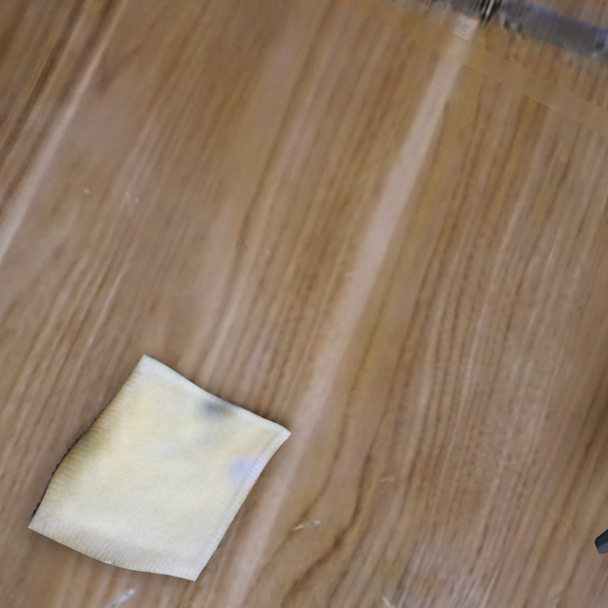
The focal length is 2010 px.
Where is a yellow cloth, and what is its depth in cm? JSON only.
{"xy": [164, 456], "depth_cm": 94.2}
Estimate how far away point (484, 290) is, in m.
0.99
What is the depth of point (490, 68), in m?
1.04
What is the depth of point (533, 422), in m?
0.97
